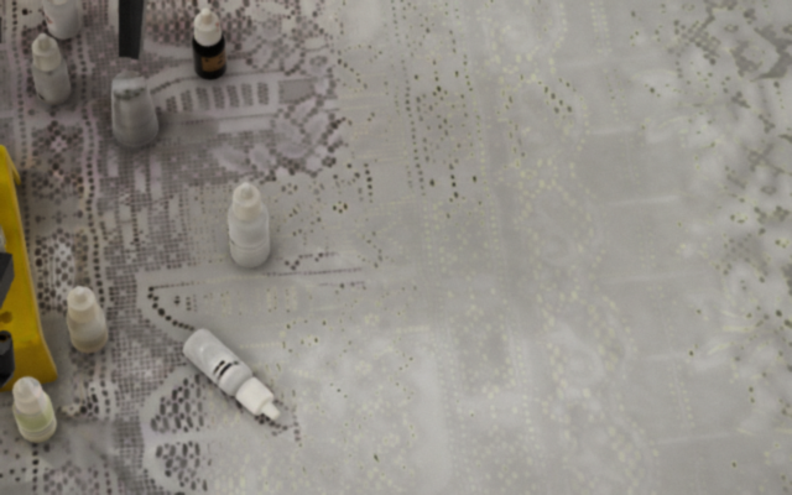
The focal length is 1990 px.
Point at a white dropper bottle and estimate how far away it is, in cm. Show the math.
Pixel: (256, 243)
Opposite edges: (229, 236), (268, 233)
Apparent size = √((268 - 229)² + (236 - 233)²) = 39 px
Actual size ≈ 2.6 cm
Depth = focal length · actual size / apparent size = 1990 · 2.6 / 39 = 132.7 cm
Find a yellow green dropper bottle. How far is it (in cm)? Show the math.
Pixel: (42, 431)
Opposite edges: (17, 424), (54, 413)
Apparent size = √((54 - 17)² + (424 - 413)²) = 39 px
Actual size ≈ 2.4 cm
Depth = focal length · actual size / apparent size = 1990 · 2.4 / 39 = 122.5 cm
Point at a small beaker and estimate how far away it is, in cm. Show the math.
Pixel: (137, 114)
Opposite edges: (112, 109), (154, 107)
Apparent size = √((154 - 112)² + (109 - 107)²) = 42 px
Actual size ≈ 2.8 cm
Depth = focal length · actual size / apparent size = 1990 · 2.8 / 42 = 132.7 cm
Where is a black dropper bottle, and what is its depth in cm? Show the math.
Pixel: (217, 62)
Opposite edges: (193, 58), (226, 55)
Apparent size = √((226 - 193)² + (58 - 55)²) = 33 px
Actual size ≈ 2.3 cm
Depth = focal length · actual size / apparent size = 1990 · 2.3 / 33 = 138.7 cm
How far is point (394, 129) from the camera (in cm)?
137.7
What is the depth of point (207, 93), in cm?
138.6
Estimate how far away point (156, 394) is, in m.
1.274
